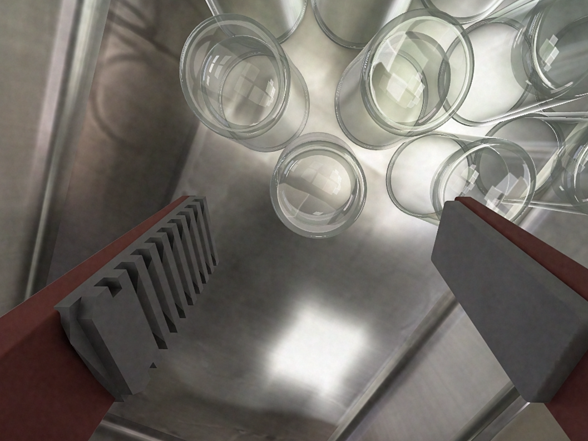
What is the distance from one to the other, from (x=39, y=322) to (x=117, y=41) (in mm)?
178

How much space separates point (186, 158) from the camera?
0.565 feet

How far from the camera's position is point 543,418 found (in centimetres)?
16.6

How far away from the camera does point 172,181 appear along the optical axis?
0.579 feet

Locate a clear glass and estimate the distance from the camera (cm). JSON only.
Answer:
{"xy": [307, 178], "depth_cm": 11.0}

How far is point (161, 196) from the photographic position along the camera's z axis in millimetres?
180

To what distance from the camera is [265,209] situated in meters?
0.176

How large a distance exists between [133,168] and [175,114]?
1.73 inches

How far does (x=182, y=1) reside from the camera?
0.498ft

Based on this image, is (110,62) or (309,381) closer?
(110,62)

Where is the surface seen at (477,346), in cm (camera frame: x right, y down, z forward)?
(11.6, 8.0, 15.5)

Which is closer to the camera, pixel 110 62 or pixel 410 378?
pixel 110 62

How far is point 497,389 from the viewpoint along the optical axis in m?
0.135

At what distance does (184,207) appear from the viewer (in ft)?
0.209

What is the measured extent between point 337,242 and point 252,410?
169mm

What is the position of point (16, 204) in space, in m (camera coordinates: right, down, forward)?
(-0.165, -0.008, 0.175)

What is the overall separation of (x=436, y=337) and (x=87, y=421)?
206 mm

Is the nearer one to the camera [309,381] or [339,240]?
[339,240]
